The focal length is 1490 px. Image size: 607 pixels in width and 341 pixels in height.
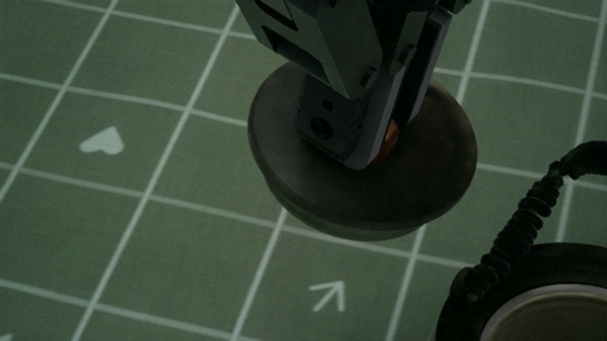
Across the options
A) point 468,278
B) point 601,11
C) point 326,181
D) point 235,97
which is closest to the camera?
point 326,181

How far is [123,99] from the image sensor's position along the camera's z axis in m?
0.547

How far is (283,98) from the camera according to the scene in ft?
1.242

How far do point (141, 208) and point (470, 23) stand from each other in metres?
0.160

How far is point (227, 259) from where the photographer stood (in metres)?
0.490

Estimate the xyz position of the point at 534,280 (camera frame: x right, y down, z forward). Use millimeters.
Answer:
(64, 30, 412)

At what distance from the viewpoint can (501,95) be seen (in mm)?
554

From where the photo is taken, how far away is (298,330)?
46.9cm

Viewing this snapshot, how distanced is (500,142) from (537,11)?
0.081m

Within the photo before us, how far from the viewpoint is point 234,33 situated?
57.6cm

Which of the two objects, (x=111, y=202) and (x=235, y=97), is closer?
(x=111, y=202)

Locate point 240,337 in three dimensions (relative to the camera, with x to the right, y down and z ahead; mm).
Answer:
(-20, 52, 466)

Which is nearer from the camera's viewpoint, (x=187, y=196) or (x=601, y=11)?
(x=187, y=196)

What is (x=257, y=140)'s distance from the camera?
36.8 cm

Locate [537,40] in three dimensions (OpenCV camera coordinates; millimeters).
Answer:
(91, -50, 578)

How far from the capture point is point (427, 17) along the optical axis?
1.138 feet

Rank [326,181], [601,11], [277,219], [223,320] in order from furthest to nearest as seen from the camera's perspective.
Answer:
[601,11]
[277,219]
[223,320]
[326,181]

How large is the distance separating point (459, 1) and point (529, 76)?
0.738 feet

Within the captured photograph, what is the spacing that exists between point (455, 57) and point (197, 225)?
13.1 cm

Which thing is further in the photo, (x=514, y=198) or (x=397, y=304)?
(x=514, y=198)

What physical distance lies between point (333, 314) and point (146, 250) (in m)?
0.067

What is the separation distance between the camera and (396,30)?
0.316 meters

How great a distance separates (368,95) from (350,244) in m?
0.162
